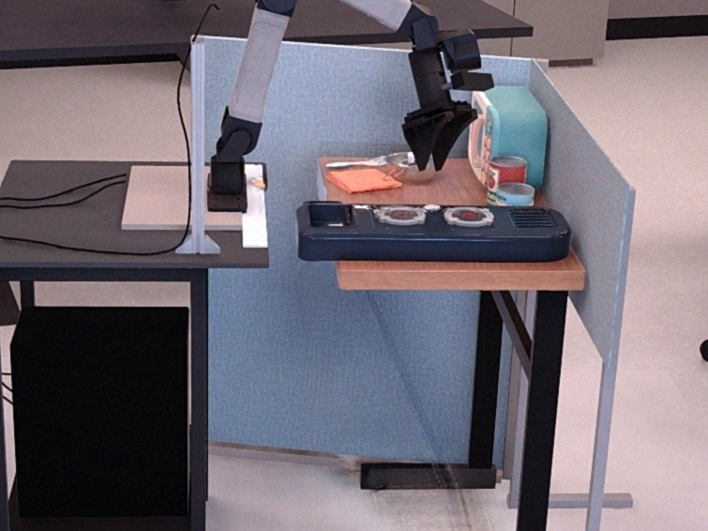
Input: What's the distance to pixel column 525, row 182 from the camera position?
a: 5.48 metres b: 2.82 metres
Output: b
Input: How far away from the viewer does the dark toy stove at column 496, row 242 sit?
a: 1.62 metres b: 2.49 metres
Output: b
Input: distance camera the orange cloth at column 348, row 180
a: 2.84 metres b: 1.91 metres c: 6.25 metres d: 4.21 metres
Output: a
